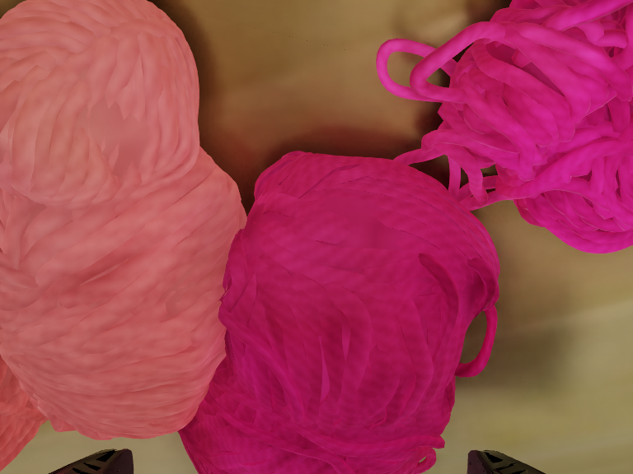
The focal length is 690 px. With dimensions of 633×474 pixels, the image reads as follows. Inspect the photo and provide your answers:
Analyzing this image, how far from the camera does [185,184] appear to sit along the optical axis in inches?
4.24

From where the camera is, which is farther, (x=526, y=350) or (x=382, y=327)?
(x=526, y=350)

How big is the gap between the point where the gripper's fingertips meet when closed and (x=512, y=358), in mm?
57

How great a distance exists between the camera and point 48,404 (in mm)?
125

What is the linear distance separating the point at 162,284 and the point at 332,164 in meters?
0.03

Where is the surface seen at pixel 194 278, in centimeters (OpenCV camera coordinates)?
(-2.0, 0.7, 11.3)

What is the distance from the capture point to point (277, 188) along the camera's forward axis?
4.63 inches

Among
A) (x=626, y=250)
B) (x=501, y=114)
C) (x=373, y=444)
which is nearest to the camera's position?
(x=501, y=114)

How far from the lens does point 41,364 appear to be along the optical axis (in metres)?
0.11

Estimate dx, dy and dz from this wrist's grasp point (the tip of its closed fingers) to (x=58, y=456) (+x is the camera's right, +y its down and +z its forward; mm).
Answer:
(-71, 16, 36)

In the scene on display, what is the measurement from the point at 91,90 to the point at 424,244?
0.06 m

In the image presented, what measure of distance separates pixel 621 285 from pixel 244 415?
92 mm

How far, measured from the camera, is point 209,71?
12.8 centimetres

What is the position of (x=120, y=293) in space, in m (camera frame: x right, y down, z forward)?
(-0.030, 0.009, 0.106)

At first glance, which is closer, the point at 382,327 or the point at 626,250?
the point at 382,327

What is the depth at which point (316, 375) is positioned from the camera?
11.6 cm

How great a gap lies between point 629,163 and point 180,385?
0.08 meters

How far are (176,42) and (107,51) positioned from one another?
0.01 metres

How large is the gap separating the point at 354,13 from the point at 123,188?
0.05 m

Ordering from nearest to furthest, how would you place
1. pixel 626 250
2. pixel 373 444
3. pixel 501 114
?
pixel 501 114 → pixel 373 444 → pixel 626 250

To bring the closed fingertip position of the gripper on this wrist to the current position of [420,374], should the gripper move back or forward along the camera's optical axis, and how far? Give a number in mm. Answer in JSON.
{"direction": "back", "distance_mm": 48}

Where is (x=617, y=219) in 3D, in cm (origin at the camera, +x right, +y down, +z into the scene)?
(5.0, -0.3, 11.5)

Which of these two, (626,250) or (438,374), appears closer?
(438,374)

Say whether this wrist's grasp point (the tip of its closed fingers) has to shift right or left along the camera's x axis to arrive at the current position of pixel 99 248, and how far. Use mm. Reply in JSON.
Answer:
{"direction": "left", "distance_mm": 29}

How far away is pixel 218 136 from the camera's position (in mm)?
136

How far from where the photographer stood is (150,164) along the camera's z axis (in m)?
0.10

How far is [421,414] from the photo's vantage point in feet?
0.43
